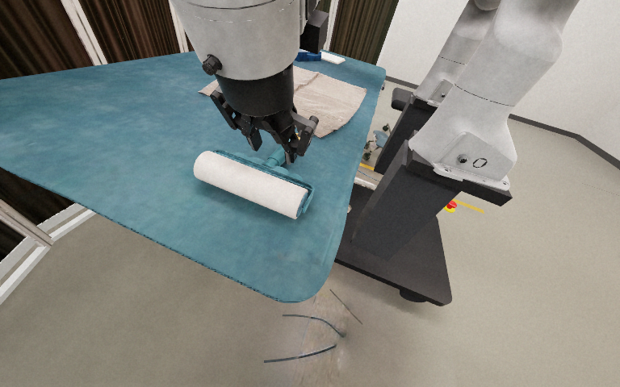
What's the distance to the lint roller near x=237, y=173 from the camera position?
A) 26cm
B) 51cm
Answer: A)
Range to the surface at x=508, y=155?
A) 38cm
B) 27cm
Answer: A)
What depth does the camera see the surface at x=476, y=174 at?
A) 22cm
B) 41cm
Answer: B)
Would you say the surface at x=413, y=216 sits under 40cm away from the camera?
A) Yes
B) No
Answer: B)
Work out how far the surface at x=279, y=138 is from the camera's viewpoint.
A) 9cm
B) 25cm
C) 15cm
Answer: B)
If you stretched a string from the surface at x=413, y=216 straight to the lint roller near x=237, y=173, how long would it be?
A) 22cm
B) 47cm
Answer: B)
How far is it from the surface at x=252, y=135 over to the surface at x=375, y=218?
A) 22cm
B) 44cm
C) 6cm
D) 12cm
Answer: B)
